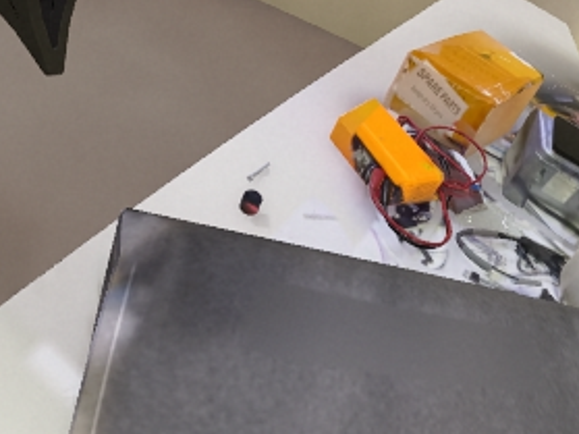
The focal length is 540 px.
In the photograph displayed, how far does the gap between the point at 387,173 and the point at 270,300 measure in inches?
10.11

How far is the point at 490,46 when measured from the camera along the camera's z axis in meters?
0.658

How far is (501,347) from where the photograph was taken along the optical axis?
334mm

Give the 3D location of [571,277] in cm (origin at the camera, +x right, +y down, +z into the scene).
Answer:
(29.4, 6.9, 51.5)

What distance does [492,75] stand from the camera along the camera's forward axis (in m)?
0.599

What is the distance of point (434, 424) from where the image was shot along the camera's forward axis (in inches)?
11.10

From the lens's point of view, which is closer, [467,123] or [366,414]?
[366,414]

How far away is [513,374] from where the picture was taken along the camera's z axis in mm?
321

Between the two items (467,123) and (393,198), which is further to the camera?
(467,123)

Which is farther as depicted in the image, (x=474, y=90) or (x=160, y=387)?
(x=474, y=90)

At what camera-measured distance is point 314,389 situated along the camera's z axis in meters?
0.276

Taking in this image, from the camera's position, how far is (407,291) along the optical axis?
1.122 feet

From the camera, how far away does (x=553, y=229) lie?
1.993 feet

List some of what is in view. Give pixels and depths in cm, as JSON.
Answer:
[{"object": "orange box", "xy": [432, 90], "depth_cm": 60.1}, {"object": "orange multimeter", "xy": [389, 146], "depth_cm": 54.9}]

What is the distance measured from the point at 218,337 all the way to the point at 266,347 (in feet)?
0.085

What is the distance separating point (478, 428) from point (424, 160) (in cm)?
32.5

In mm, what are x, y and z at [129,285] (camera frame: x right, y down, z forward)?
(-85, 38, 281)

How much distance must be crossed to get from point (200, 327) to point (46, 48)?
17.7cm
